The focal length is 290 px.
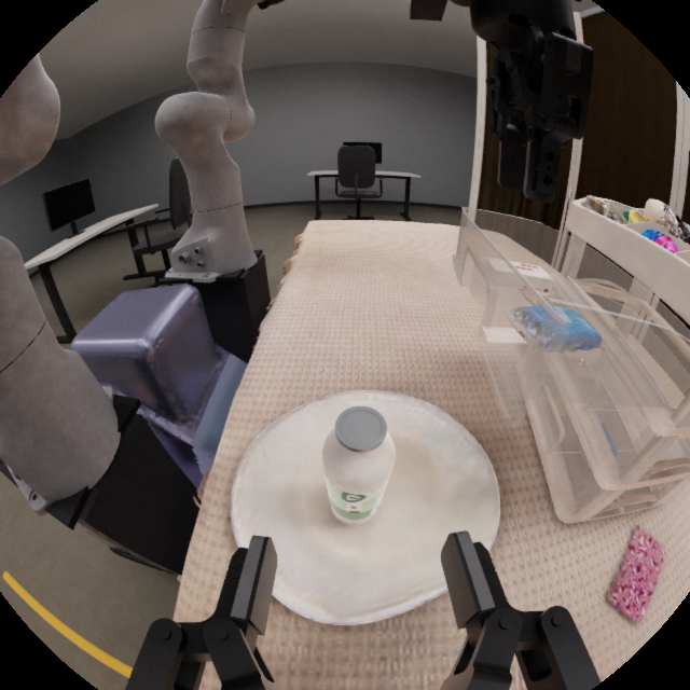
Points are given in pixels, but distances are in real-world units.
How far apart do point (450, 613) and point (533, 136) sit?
0.989ft

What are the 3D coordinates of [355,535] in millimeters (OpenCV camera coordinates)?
(7, 136, 178)

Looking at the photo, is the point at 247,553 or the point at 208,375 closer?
the point at 247,553

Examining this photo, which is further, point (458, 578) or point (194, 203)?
point (194, 203)

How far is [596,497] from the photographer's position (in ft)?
0.47

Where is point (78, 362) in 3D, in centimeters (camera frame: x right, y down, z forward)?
(-27.7, 1.8, 21.4)

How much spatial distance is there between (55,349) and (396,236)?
79.5 centimetres

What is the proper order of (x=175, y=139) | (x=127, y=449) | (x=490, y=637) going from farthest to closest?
(x=175, y=139)
(x=127, y=449)
(x=490, y=637)

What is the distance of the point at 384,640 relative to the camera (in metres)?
0.12

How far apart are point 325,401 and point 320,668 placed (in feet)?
0.74

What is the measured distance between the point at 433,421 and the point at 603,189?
104.8 centimetres

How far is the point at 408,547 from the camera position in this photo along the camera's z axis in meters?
0.17

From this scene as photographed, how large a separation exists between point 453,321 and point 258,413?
0.30 m

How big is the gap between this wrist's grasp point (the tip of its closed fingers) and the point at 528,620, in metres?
0.07

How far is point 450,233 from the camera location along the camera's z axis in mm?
853

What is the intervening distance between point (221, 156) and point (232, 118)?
0.09 metres

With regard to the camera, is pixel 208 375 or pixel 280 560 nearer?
pixel 280 560

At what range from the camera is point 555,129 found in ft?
0.31

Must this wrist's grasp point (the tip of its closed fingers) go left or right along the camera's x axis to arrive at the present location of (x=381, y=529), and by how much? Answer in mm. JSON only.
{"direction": "right", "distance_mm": 20}

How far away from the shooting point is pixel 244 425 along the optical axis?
26.5 centimetres

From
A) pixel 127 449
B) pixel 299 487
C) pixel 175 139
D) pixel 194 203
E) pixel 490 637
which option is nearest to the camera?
pixel 490 637

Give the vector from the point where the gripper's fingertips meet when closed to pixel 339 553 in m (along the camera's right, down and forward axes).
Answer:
(-0.011, 0.063, 0.070)

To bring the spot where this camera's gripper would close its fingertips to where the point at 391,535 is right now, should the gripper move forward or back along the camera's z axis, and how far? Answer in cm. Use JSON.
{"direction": "forward", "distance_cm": 8.1}

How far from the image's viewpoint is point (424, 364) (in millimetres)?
337

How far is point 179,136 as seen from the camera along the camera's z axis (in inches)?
13.69

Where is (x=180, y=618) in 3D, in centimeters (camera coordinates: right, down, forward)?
(-11.4, 18.9, 11.5)

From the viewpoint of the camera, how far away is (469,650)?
53 millimetres
